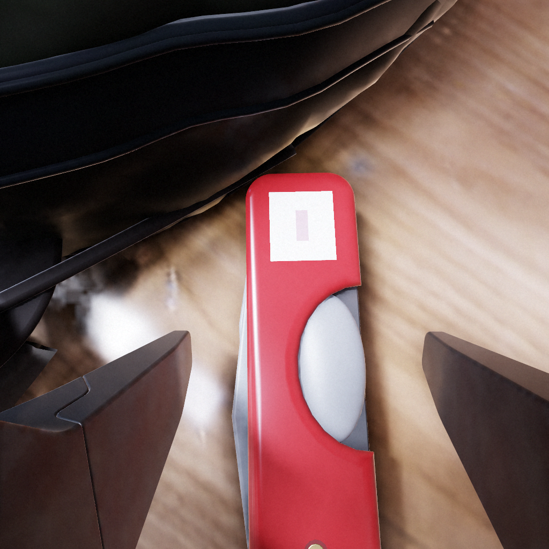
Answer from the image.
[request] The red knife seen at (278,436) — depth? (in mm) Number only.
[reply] 102
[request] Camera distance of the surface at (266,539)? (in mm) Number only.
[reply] 97
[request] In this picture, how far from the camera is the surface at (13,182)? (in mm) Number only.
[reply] 84
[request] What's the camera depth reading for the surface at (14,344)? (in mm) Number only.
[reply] 104
